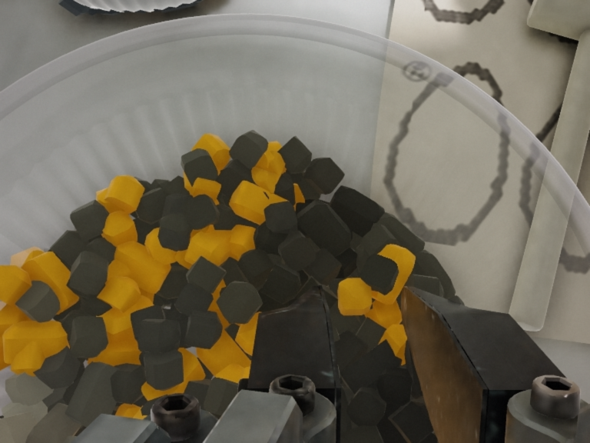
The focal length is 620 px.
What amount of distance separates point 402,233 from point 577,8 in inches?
3.78

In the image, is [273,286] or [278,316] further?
[273,286]

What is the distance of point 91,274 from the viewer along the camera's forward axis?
144mm

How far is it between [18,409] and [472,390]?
10.4cm

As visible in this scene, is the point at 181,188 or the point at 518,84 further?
the point at 518,84

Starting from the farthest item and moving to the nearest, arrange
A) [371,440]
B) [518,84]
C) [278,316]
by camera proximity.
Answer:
[518,84] > [371,440] > [278,316]

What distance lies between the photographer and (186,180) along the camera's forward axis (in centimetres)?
15.8

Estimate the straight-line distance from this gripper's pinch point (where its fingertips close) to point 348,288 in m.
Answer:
0.006

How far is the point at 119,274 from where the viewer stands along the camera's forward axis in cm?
15.2

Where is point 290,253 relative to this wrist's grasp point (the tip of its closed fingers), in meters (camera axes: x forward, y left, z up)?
(0.011, 0.016, 0.009)

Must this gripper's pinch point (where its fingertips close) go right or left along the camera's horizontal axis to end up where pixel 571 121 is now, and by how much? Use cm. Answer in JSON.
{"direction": "right", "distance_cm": 6.4}

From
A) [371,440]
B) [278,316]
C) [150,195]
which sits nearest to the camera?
[278,316]

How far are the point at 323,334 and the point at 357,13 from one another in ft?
0.474

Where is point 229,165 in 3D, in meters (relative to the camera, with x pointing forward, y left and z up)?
(0.155, 0.016, 0.014)

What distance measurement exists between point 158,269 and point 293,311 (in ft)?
0.192

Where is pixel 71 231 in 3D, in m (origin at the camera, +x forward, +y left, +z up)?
(0.155, 0.055, -0.002)

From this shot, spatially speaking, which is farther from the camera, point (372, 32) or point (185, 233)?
point (372, 32)

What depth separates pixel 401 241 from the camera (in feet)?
0.511

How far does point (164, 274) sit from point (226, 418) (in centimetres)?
10.1

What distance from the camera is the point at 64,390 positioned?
14.6 cm

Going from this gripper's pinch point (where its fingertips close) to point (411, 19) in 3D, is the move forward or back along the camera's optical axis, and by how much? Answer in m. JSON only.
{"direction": "forward", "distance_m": 0.065}

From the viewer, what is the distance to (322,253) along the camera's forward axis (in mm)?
155

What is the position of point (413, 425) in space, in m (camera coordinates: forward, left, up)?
(0.136, -0.026, -0.044)

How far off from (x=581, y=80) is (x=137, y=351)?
14.6 cm

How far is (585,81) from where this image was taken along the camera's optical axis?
0.183 m

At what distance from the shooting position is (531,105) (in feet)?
0.632

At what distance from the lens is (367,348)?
0.498 feet
